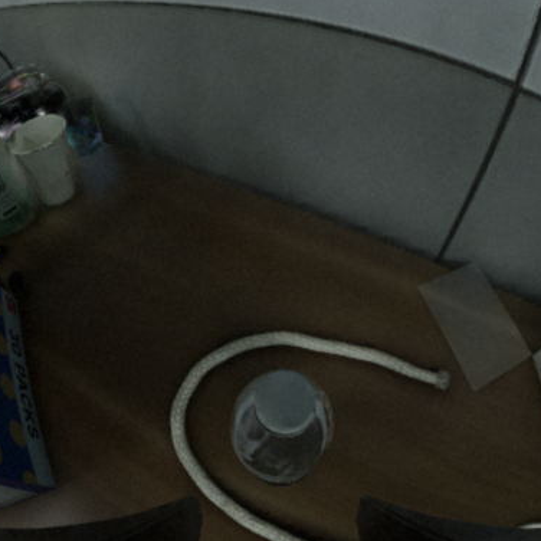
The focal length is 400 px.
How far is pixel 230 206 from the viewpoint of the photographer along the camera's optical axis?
0.51m

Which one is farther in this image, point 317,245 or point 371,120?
point 317,245

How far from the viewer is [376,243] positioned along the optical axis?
0.47m

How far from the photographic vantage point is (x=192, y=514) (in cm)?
8.9

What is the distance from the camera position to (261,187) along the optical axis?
1.843ft

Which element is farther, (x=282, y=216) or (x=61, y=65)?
(x=61, y=65)

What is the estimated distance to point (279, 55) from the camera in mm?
374

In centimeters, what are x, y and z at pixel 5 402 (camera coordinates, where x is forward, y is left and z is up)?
(30.1, 24.7, -12.4)

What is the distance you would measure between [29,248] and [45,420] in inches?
9.61

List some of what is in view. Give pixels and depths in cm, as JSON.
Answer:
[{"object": "spray bottle", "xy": [0, 212], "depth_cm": 45.0}, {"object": "thick white rope", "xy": [189, 461], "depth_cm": 32.4}, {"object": "translucent flat sheet", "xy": [475, 348], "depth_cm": 38.4}, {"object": "white cup", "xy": [48, 177], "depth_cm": 46.7}]

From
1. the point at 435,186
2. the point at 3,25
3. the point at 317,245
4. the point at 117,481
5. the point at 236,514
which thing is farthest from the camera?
the point at 3,25

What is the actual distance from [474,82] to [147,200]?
418 millimetres

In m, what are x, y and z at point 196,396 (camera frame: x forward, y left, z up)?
(0.371, 0.072, -0.122)

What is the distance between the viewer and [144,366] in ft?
1.27

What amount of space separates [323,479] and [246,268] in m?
0.24

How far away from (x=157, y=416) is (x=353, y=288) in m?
0.25

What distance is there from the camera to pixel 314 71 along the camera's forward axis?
37.1 cm

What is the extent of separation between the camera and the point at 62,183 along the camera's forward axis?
0.49 metres
